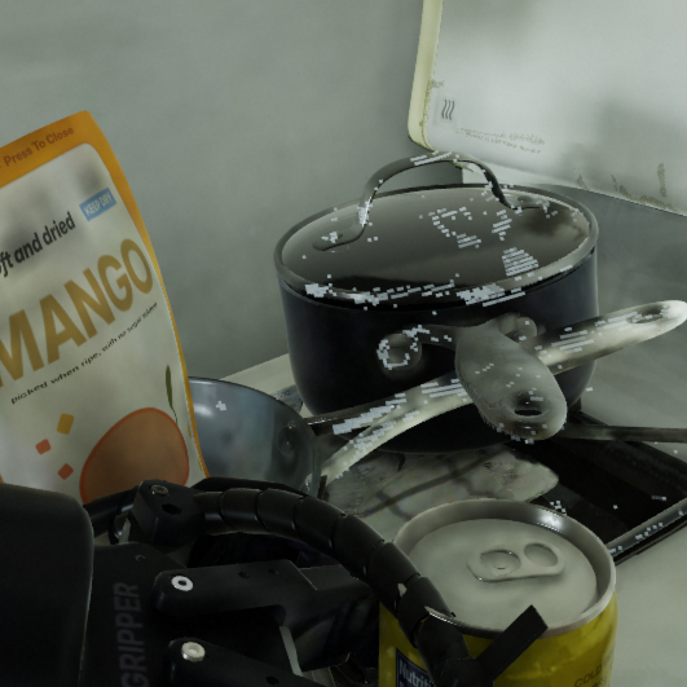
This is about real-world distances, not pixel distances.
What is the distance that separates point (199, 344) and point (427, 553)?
18.43 inches

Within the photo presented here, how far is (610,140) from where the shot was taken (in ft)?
1.830

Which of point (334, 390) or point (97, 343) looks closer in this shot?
point (97, 343)

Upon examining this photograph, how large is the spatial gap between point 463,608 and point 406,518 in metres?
0.233

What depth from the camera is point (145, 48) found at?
627 mm

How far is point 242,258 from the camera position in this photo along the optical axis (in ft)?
2.317

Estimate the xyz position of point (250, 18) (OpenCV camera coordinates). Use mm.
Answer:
(-58, -203, 656)

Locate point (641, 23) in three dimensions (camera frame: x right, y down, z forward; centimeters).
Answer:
(15.4, -16.5, 53.5)

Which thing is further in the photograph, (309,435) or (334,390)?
(334,390)

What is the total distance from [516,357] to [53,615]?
0.207 m

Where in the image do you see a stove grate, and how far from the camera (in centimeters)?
(646, 528), 49.5 centimeters

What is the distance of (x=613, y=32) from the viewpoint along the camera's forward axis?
21.69 inches

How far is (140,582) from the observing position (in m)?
0.255

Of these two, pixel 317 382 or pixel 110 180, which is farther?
pixel 317 382

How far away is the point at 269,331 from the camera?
73.6cm

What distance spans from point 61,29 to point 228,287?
0.196m

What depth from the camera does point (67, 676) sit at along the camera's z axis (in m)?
0.201

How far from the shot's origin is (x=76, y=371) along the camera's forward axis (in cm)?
37.6

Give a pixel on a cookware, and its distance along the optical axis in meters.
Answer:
[325, 255], 0.522 meters
